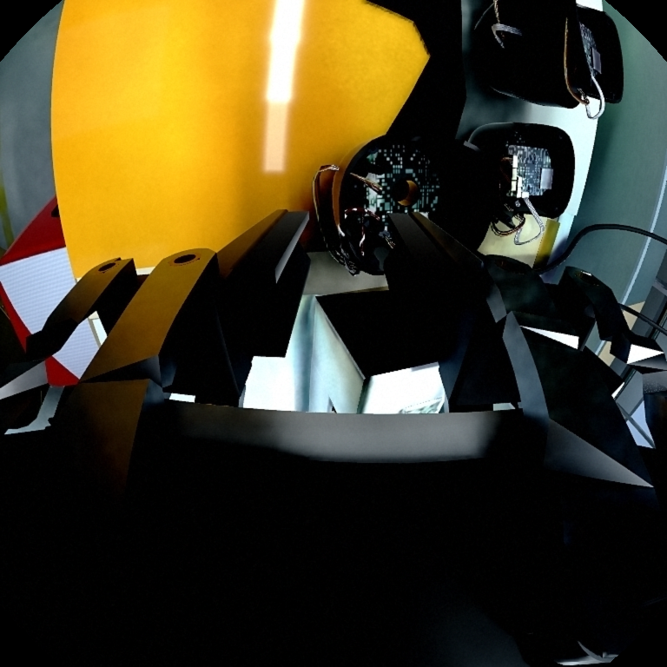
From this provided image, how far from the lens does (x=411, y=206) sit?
0.515ft

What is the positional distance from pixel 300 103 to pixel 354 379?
0.144 m

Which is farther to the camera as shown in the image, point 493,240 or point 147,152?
point 493,240

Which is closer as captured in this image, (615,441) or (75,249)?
(615,441)

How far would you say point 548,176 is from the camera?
0.152 m

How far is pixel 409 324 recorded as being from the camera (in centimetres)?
6.8

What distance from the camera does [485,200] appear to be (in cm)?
13.4

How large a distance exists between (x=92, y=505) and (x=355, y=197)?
15.7 centimetres

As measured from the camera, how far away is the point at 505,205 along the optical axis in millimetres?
171

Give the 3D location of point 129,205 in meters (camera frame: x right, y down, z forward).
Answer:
(-0.105, -0.066, 0.118)

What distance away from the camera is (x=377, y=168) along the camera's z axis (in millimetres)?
126

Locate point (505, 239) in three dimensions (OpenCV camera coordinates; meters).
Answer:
(0.153, -0.083, 0.223)

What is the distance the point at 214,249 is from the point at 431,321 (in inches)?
5.23

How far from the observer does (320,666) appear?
0.029 feet

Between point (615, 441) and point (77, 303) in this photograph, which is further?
point (77, 303)

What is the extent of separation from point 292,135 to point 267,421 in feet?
0.500

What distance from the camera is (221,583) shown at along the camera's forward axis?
1.3cm
